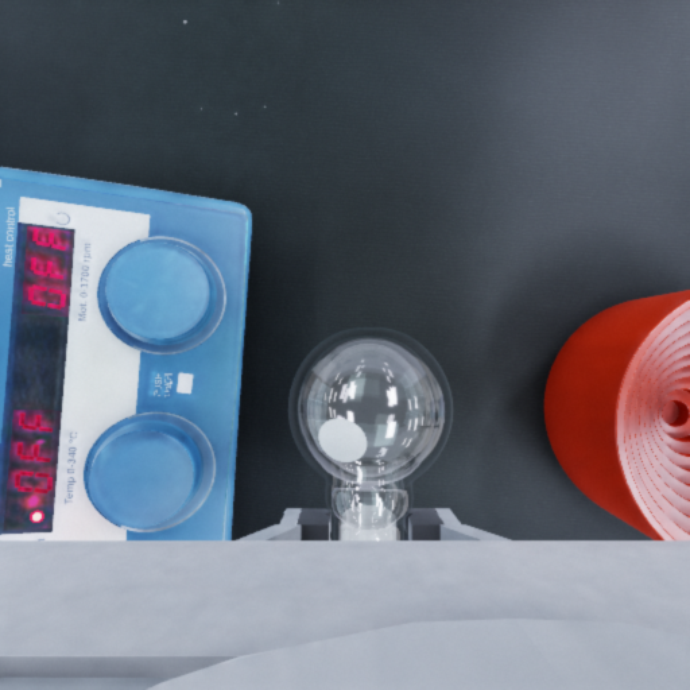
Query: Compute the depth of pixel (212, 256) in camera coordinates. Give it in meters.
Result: 0.157 m
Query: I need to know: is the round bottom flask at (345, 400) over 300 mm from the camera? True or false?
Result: false
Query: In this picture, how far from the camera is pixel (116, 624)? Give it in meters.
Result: 0.060 m
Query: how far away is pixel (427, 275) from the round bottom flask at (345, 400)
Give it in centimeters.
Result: 9.7 cm
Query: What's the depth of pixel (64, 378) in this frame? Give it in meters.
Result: 0.143 m
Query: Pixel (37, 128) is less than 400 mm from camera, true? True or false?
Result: true
